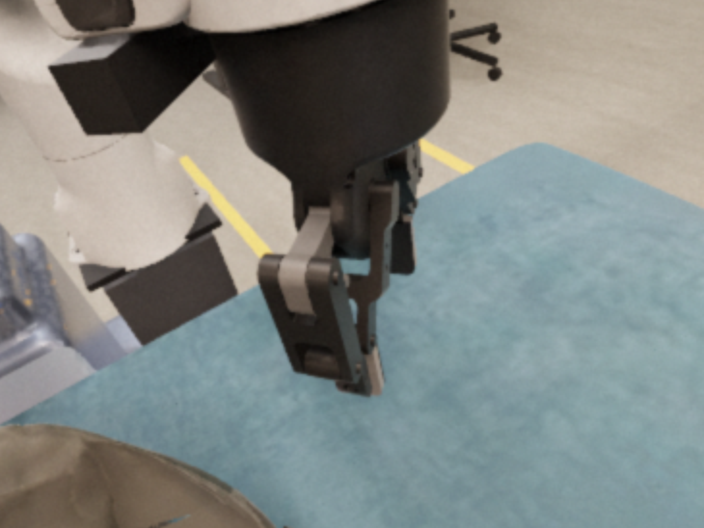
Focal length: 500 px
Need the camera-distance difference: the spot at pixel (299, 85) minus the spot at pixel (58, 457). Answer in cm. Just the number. -6.0
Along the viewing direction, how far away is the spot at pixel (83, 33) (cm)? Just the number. 14.8
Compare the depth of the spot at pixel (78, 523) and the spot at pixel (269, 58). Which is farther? spot at pixel (78, 523)
